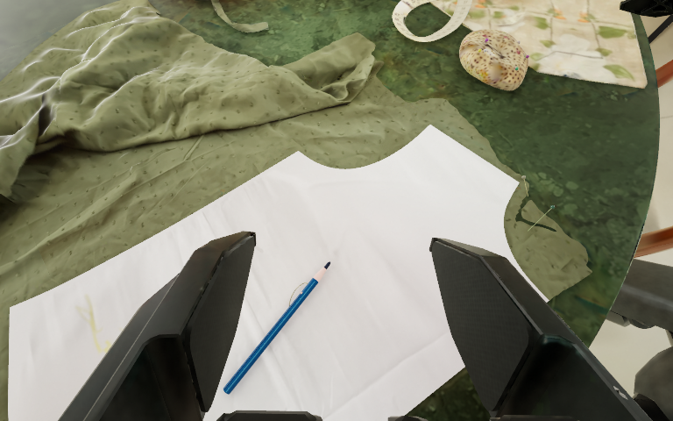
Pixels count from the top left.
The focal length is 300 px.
Input: how wide is the beige dotted pincushion located at (507,71), more than 7 in?
Output: no
Input: Find the depth of the green fabric strip located at (222,13). In inches, please.
Output: Close to 16.9 in.
Input: Depth estimate for the beige dotted pincushion located at (507,71), please. In inches, please.
Output: About 13.9 in.
Input: Which of the blue pencil located at (258,350) or the olive green fabric located at (132,121) is the shorter distance from the camera?
Output: The blue pencil sits closer.
